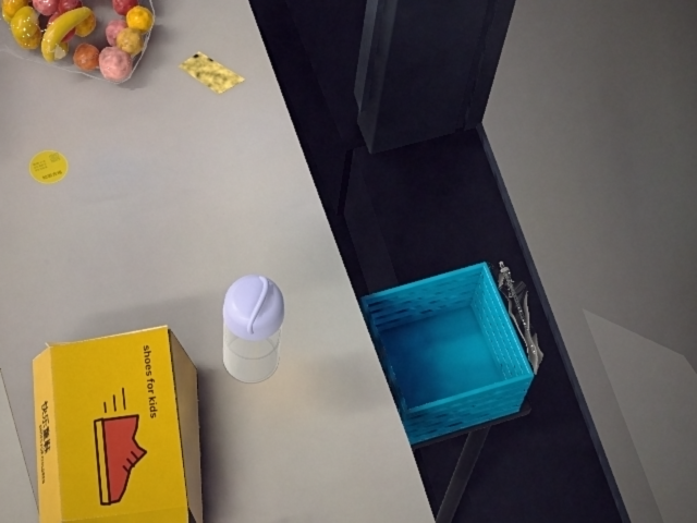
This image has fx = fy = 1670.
Now find how far the yellow black box at (122, 402) is from the surface at (131, 483). Measure in m.
0.09
Camera-to-yellow black box at (122, 402) range, in m?
1.73
How much distance separates the camera from the clear water bottle at (252, 366), in m?
1.79
Between the surface at (48, 221) and the clear water bottle at (252, 366), how far is it, in m?
0.31
Find the depth of the teal crate at (456, 321). Measure in m.
2.06
Depth estimate for the surface at (161, 394), please. Measure in m.
1.74
Say the depth of the surface at (147, 211). Measure in m.
1.93
Depth order question: does the surface at (131, 483) come after the surface at (192, 19) going away from the camera? (Y/N)
N
